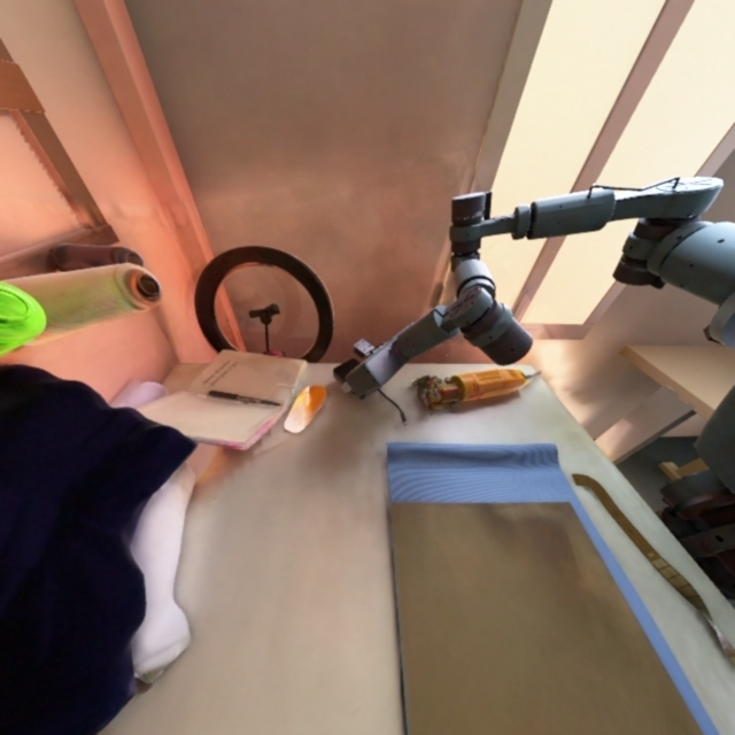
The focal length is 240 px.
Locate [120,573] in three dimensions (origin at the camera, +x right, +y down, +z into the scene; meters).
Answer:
(-0.227, 0.189, 0.224)

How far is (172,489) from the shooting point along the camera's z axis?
32.3 centimetres

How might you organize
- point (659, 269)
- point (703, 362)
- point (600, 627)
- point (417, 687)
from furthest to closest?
point (703, 362) > point (659, 269) > point (600, 627) > point (417, 687)

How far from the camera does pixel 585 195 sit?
414 mm

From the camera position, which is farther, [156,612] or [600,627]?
[600,627]

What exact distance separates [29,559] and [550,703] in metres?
0.483

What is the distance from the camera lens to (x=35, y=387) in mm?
267

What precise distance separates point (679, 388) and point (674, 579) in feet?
2.768

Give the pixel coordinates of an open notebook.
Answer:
[186, 407]

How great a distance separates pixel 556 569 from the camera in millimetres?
322

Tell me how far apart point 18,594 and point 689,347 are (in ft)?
5.841

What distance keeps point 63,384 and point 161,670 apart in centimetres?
32.0

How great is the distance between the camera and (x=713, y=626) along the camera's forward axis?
0.942ft

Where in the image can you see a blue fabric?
[472,462]

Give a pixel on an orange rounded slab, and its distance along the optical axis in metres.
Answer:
[295, 422], 0.467 metres

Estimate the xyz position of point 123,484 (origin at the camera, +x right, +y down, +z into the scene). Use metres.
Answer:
(-0.260, 0.124, 0.261)

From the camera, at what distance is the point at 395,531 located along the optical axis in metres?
0.344

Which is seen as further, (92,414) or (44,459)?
(92,414)

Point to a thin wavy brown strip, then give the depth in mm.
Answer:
(644,548), 348 mm

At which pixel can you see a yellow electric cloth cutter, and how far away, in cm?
(461,388), 50.0 cm

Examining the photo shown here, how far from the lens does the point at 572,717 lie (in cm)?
23.7

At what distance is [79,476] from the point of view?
0.241 m

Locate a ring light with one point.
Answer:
(207,296)
